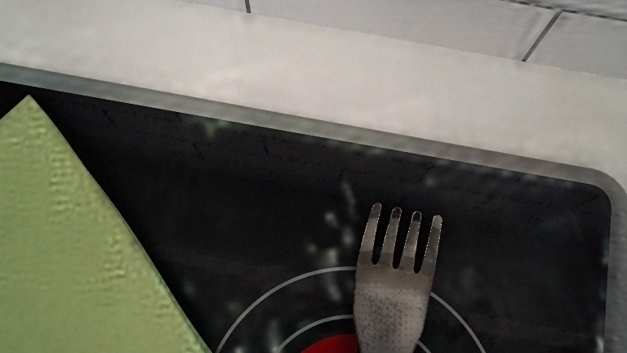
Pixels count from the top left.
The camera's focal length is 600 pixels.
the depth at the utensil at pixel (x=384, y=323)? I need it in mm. 182 mm
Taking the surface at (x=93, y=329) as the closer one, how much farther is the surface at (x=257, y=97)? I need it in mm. 32 mm
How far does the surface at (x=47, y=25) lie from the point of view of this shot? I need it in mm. 212 mm
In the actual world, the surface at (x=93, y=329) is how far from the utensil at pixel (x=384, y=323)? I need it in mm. 86 mm
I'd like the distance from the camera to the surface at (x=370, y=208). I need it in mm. 195 mm
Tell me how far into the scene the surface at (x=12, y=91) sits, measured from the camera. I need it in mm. 201 mm
